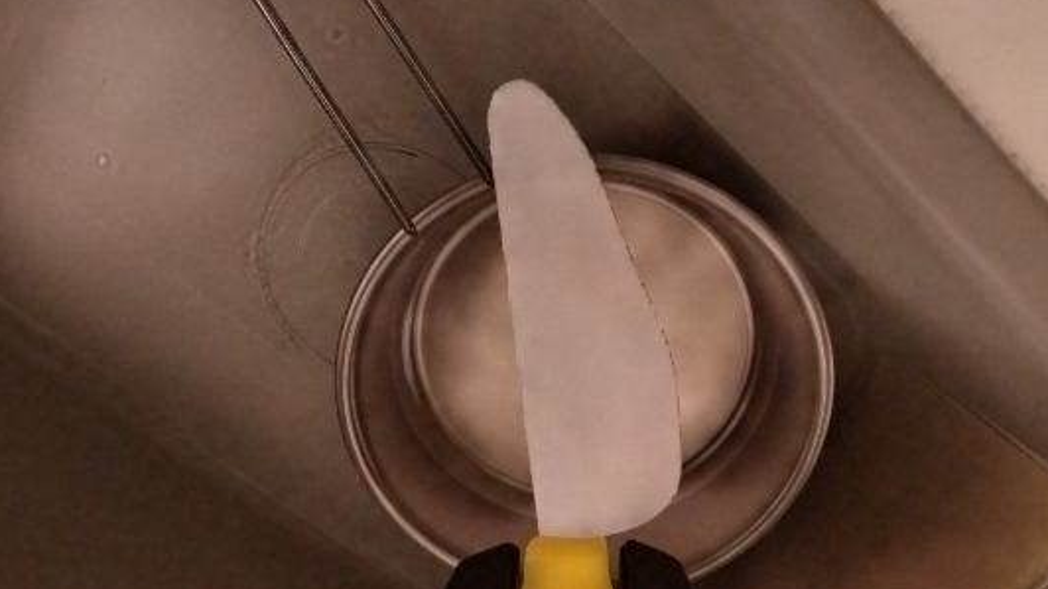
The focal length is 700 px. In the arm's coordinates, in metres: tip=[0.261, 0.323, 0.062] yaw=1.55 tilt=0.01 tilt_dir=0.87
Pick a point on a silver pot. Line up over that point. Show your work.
Silver pot: pixel (426, 304)
Going straight down, the gripper lands at: (575, 457)
Offset right in the picture ≈ -0.035 m
Offset up in the picture ≈ 0.041 m
Picture right, in the arm's axes = (cos(yaw), sin(yaw)) = (cos(1.55), sin(1.55)) = (0.021, 1.000)
Picture up, in the arm's axes = (-sin(yaw), cos(yaw)) = (-1.000, 0.021)
Move = offset right × picture right + offset up × picture up = -0.035 × (0.021, 1.000) + 0.041 × (-1.000, 0.021) = (-0.042, -0.034) m
Target = tip + move = (0.261, 0.323) + (-0.042, -0.034) = (0.219, 0.289) m
Distance to move = √((-0.042)² + (-0.034)²) = 0.054 m
Lined up to begin with (within 0.02 m)? 0.054 ≥ 0.02, so no
